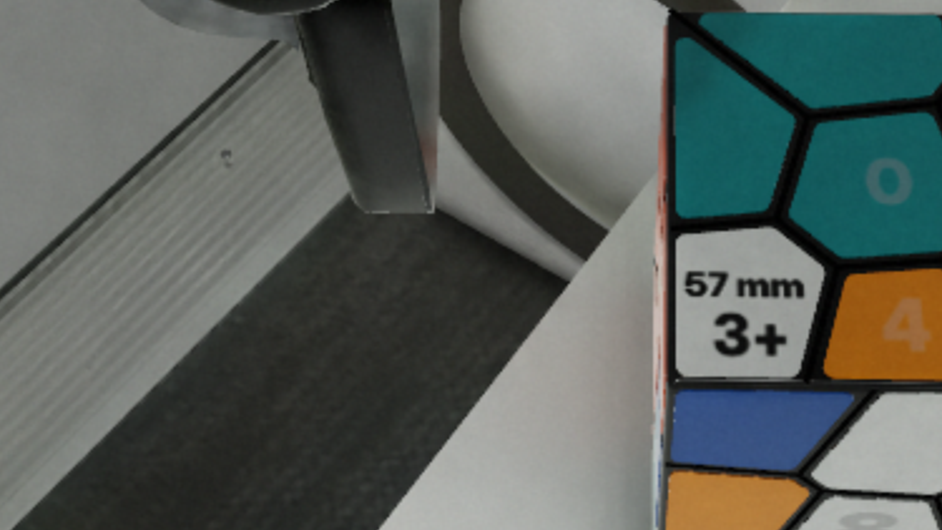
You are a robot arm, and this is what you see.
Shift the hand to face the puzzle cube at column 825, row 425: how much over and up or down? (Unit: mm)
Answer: Left 1 millimeter, down 12 millimeters
